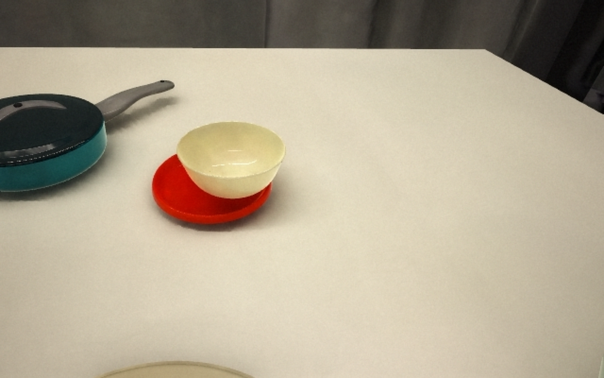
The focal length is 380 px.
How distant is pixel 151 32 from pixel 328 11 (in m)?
0.347

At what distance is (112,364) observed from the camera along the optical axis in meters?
0.195

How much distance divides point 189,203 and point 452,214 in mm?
216

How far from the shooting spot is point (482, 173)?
373mm

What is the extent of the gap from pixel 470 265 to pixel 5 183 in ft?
1.123

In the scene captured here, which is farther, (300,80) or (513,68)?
(513,68)

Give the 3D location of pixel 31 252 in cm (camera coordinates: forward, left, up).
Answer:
(24.4, 17.5, -4.1)

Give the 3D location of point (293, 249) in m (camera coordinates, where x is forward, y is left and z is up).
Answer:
(0.269, 0.006, -0.043)

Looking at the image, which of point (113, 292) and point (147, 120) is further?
point (147, 120)

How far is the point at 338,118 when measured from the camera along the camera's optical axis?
433mm

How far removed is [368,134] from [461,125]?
127 mm

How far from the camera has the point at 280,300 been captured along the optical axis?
23.5 cm

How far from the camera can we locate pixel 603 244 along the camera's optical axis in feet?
1.009

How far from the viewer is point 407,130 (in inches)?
16.78

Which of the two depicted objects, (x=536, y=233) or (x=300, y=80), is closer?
(x=536, y=233)

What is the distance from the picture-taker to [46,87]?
421 mm

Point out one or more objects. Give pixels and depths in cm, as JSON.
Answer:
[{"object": "teal frying pan", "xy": [92, 148], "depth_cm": 30.4}, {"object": "small cream bowl", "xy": [252, 164], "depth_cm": 32.1}]

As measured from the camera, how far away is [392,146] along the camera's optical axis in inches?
15.62
